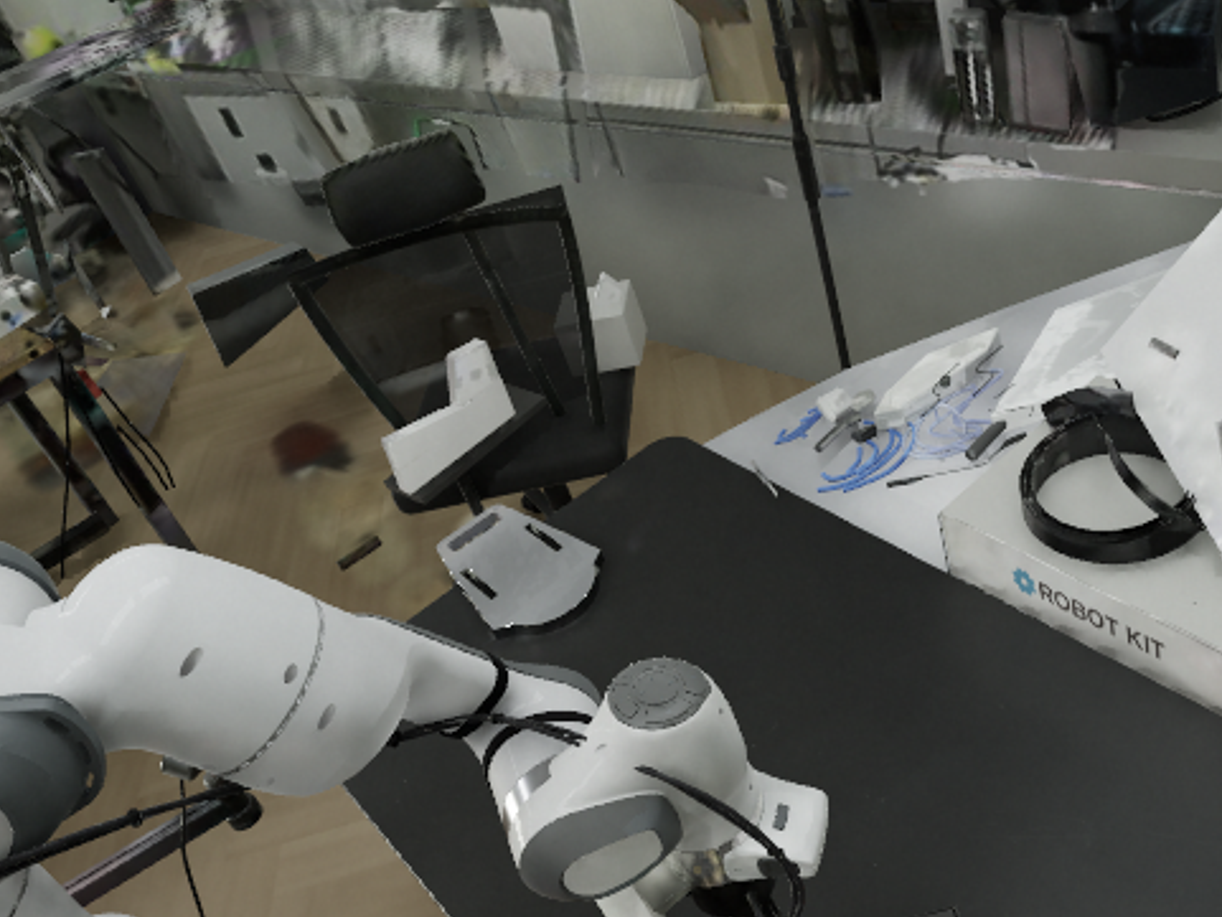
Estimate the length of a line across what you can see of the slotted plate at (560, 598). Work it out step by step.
Actual span ≈ 16.4 cm
Opposite edges: (472, 606), (568, 535)
Apparent span = √((568 − 472)² + (606 − 535)²) = 119 px
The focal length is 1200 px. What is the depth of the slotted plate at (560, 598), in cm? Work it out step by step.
Depth = focal length × actual span / apparent span = 1200 × 16.4 / 119 = 165.4 cm
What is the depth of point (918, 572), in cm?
151.1
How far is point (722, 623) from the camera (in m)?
1.522
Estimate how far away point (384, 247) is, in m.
2.128
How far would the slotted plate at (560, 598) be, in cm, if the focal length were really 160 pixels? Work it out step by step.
Depth = focal length × actual span / apparent span = 160 × 16.4 / 119 = 22.1 cm
